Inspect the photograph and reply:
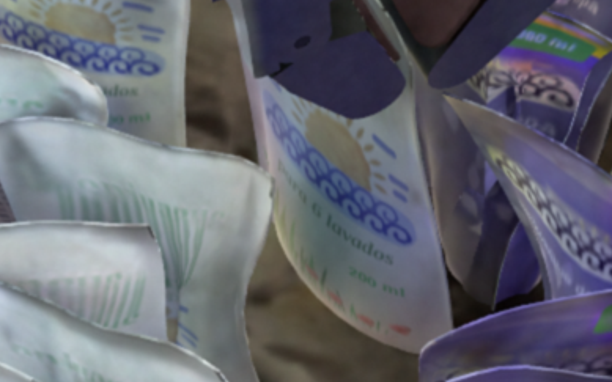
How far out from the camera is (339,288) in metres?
0.748

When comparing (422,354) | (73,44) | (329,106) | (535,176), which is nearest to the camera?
(329,106)

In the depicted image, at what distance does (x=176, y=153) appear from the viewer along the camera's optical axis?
2.197 feet

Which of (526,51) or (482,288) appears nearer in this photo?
(526,51)

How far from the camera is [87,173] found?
0.691 meters

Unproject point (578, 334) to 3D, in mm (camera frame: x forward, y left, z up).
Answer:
(647, -82, -43)

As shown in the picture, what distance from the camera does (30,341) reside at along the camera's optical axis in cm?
64.9

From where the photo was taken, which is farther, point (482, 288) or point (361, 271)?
point (482, 288)

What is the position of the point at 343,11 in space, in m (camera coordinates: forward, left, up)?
(0.580, -0.010, 0.049)

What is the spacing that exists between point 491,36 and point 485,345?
9.6 cm

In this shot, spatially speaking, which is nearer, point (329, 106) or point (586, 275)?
point (329, 106)

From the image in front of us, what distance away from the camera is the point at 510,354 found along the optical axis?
65.1 cm

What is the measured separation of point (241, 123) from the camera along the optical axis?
879 mm

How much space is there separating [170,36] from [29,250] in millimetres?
144

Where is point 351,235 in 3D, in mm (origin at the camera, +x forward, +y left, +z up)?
(714, -15, -15)

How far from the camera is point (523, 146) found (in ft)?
2.231

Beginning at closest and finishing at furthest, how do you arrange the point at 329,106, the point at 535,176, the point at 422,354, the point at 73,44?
the point at 329,106 → the point at 422,354 → the point at 535,176 → the point at 73,44

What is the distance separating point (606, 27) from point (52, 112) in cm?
20.2

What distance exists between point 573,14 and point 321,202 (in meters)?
0.126

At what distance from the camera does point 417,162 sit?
0.651m

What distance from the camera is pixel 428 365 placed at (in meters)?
0.658

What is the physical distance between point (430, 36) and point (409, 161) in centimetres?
5.9

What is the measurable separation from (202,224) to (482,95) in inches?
4.35
